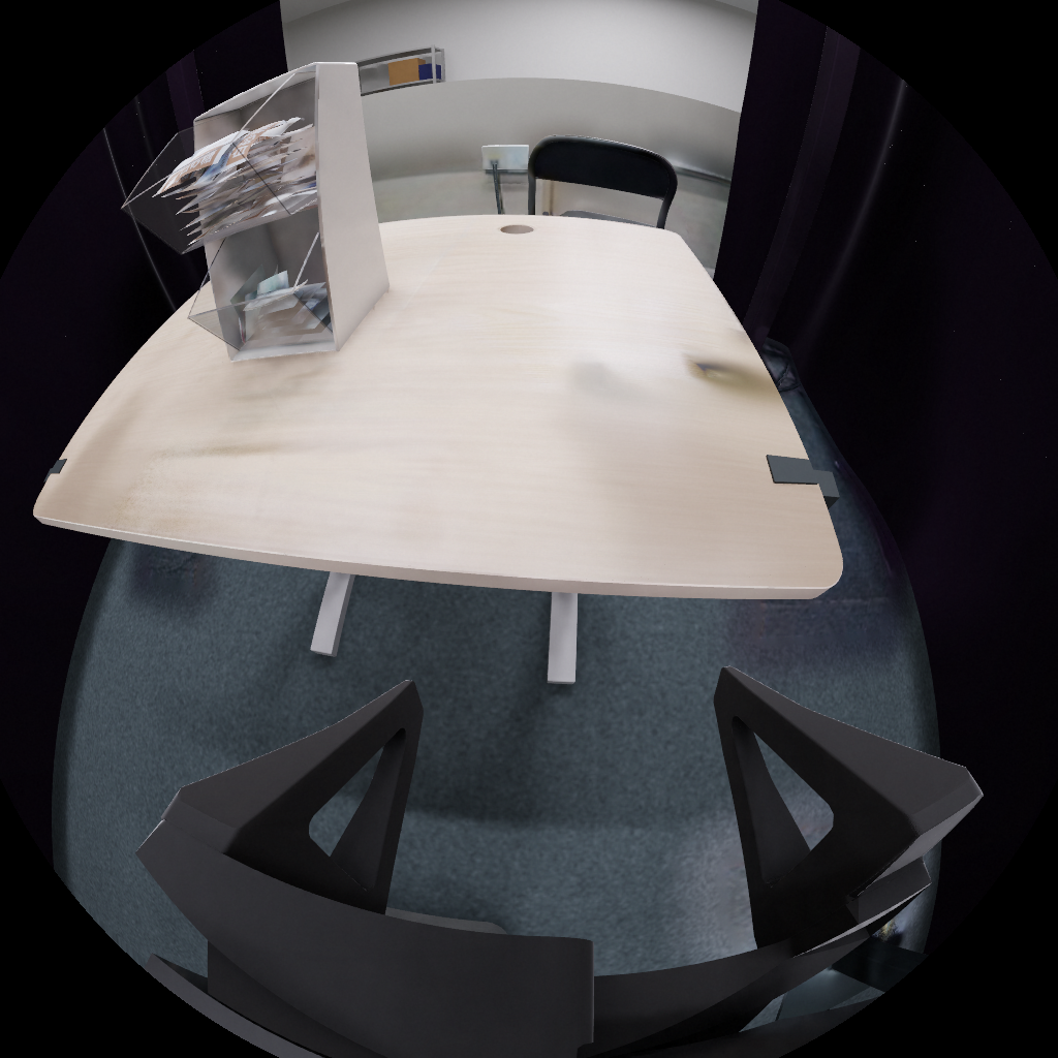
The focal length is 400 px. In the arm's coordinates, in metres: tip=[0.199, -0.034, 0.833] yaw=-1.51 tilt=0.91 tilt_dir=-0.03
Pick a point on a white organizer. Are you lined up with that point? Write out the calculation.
White organizer: at (315, 186)
Spot straight below the gripper: (528, 738)
Gap right in the image ≈ -0.171 m
Gap up in the image ≈ 0.300 m
Image right, in the arm's axes = (cos(yaw), sin(yaw)) = (cos(-1.51), sin(-1.51)) = (0.061, -0.998)
Image up, in the arm's axes = (-sin(yaw), cos(yaw)) = (0.998, 0.061)
Move = gap right · image right + gap up · image up = -0.171 · (0.061, -0.998) + 0.300 · (0.998, 0.061) = (0.289, 0.189) m
Goal = tip + move = (0.199, -0.034) + (0.289, 0.189) = (0.488, 0.155) m
Distance to move = √(0.289² + 0.189²) = 0.345 m
Lined up (within 0.02 m)? 0.345 ≥ 0.02, so no
